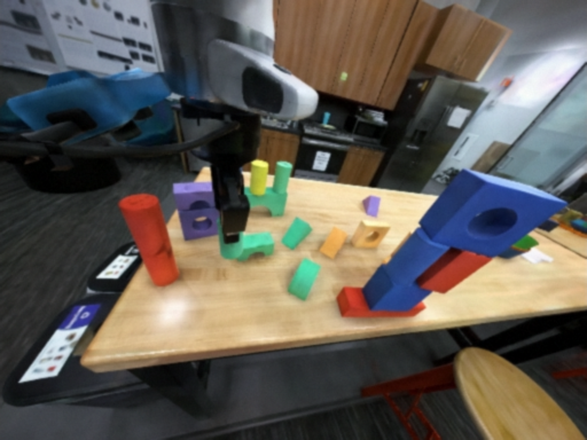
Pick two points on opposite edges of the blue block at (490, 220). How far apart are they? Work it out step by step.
Actual size ≈ 8.5 cm
Opposite edges: (481, 255), (502, 178)
Size in pixels = √((502 - 481)² + (255 - 178)²) = 80 px
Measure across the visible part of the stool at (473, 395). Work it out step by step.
Actual size ≈ 22.7 cm
Opposite edges: (473, 347), (473, 422)
Size in pixels = 422 - 347 = 75 px
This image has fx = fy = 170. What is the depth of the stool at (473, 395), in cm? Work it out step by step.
Distance from the camera = focal length · actual size / size in pixels = 170 · 22.7 / 75 = 51.5 cm
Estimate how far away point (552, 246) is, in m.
0.717
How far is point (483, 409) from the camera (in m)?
0.486
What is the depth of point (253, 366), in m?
0.965
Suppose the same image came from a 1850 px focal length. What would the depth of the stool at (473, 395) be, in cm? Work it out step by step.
Distance from the camera = focal length · actual size / size in pixels = 1850 · 22.7 / 75 = 559.9 cm
